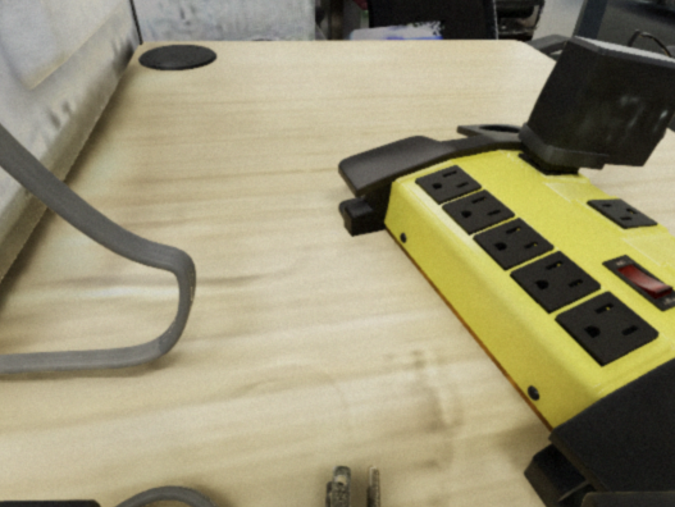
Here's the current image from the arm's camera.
What distance is the gray power cord at column 74, row 214 from the camera at? Give it in mm. Digits only.
Answer: 154
What distance is the yellow power strip at column 594, row 354 from the camera at? Give it in mm. Digits only.
Answer: 166
What distance is the surface at column 246, row 206 from the camera at? Give it in mm. Digits only.
Answer: 311
What distance is the black power adapter at column 628, row 94 from the camera at? Give it in mm. Digits only.
Answer: 244
What distance is the surface at column 437, row 108 from the camera at? Give it in mm. Digits only.
Answer: 451
What distance is the red rocker switch at column 637, row 275 from the camera at? Give it in mm. Digits only.
Answer: 198
I'd like to know which is nearer the camera: the surface at column 223, row 211 or the surface at column 154, row 434.
Answer: surface at column 154, row 434
For this image, is the camera closer to the surface at column 205, row 132 or not, when compared with the surface at column 665, row 400? (yes/no)
Answer: no
